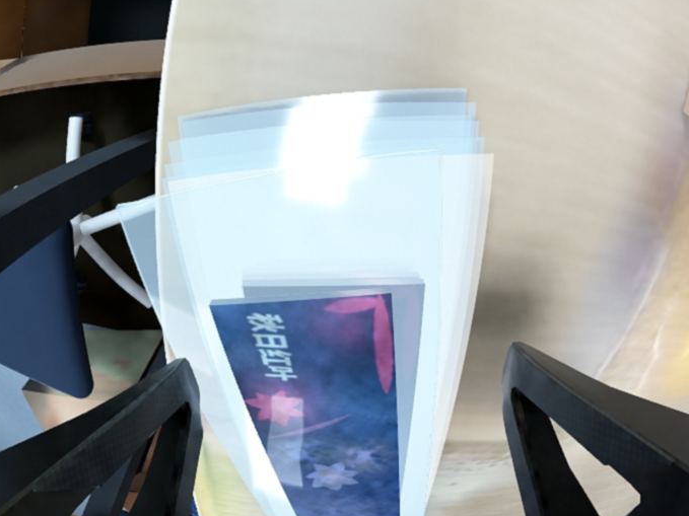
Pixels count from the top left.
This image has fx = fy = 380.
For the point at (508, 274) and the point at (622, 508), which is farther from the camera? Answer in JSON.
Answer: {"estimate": "point at (622, 508)"}
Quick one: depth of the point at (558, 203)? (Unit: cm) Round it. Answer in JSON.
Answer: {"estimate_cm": 11}
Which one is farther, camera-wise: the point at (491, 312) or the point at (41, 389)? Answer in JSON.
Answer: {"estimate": "point at (41, 389)"}
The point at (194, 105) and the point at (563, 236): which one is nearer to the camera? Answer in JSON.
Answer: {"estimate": "point at (194, 105)"}
